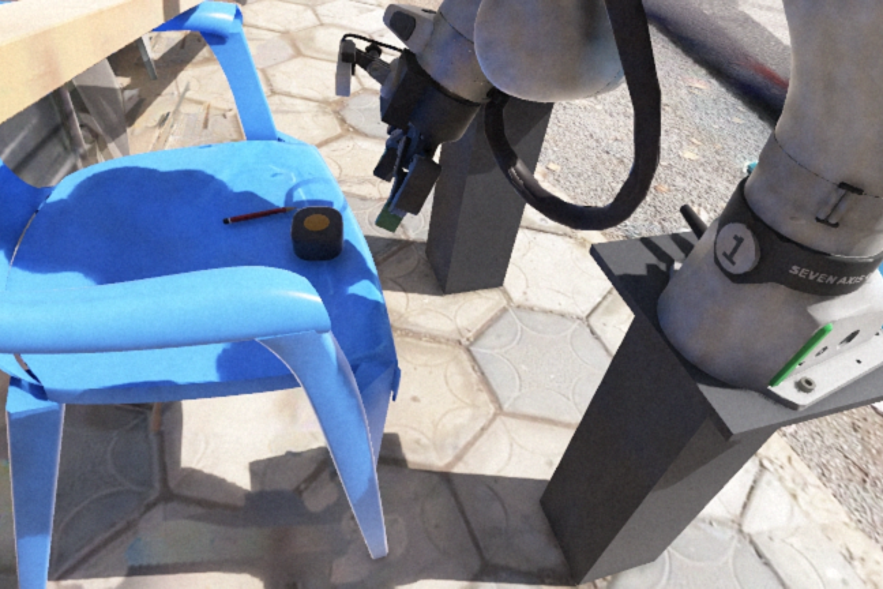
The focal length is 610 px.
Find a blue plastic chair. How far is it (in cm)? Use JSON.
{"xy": [116, 231], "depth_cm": 73.1}
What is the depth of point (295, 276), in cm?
45.0
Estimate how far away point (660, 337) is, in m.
0.57
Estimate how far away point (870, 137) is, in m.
0.38
